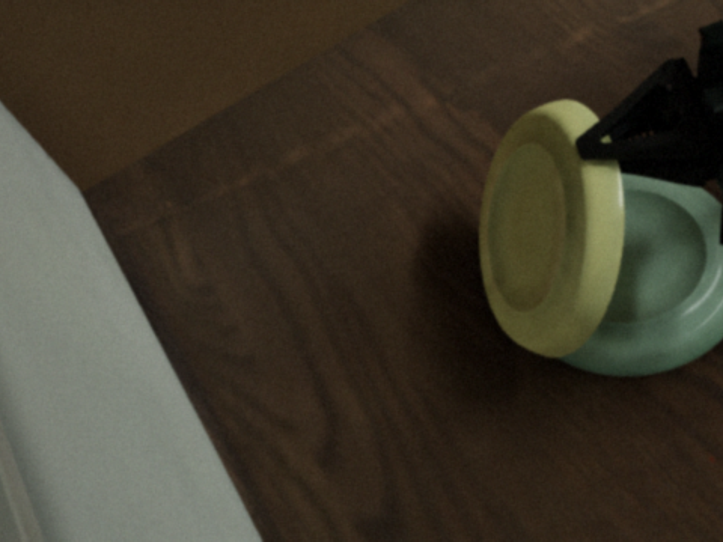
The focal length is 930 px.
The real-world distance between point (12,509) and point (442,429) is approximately forty-three centimetres.
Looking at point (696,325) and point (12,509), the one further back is point (696,325).
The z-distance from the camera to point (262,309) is eighty centimetres.
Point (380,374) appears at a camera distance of seventy-four centimetres.
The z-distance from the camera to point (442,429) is seventy centimetres.
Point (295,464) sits seventy-two centimetres from the camera.
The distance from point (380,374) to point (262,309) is thirteen centimetres.
